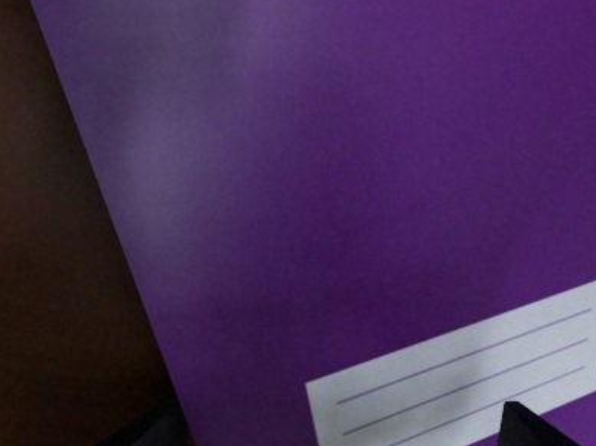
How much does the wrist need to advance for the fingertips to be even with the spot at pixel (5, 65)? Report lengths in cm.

roughly 0.8 cm

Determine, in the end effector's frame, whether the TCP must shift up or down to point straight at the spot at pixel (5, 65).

up

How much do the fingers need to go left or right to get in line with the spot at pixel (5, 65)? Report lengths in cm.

left by 5.9 cm

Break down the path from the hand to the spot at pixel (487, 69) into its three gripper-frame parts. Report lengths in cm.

right by 2.8 cm, then up by 7.3 cm, then forward by 1.6 cm

